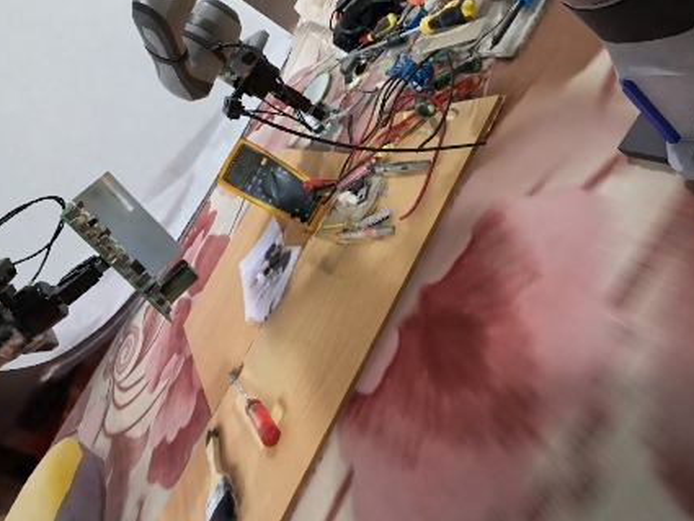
How far off is the wooden board located at (356, 289) from whoever took this picture?
1) 42.6 cm
2) 96.5 cm
3) 64.1 cm
3)
If I drew a straight line from the wooden board located at (356, 289) to the green circuit board located at (124, 224), how long would it be?
1) 45.8 cm
2) 32.7 cm
1)
What depth does the camera see the surface at (299, 165) at?
1) 64.1 cm
2) 105.8 cm
2)
